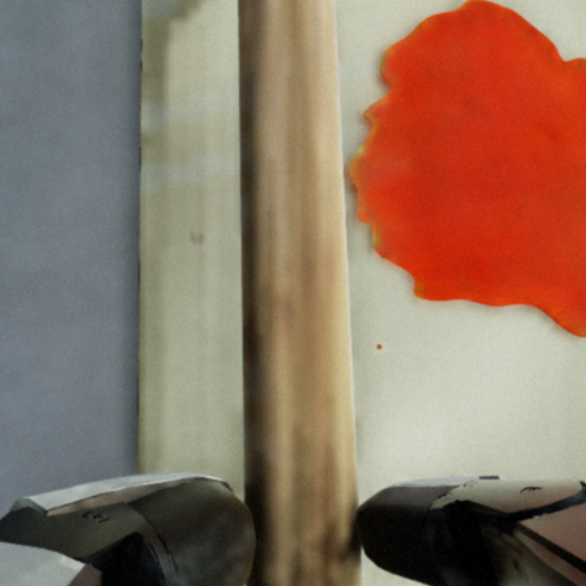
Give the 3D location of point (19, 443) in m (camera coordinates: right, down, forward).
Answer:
(-0.088, 0.048, 0.157)

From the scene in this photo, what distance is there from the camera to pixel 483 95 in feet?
0.545

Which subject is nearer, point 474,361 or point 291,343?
point 291,343

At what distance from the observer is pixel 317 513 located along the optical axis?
0.103m

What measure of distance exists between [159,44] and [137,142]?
3.4 centimetres

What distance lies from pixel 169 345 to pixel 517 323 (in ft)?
0.359

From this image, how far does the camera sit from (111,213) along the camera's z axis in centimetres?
16.8

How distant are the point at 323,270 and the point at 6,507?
0.421 ft

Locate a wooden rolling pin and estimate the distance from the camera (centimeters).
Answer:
[289,82], 11.6 centimeters

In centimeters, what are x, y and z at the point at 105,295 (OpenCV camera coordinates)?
(-6.3, 0.1, 16.4)

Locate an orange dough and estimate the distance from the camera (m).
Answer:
(538, 158), 0.164 m

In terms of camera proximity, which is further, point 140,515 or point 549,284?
point 549,284

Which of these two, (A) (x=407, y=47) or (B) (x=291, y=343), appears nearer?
(B) (x=291, y=343)

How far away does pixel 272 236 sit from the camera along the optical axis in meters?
0.112

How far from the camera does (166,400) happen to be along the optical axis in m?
0.152

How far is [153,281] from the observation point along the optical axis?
0.515 feet

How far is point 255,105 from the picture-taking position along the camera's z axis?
4.65 inches

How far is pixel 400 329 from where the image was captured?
6.22 inches

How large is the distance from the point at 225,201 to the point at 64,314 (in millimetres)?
66
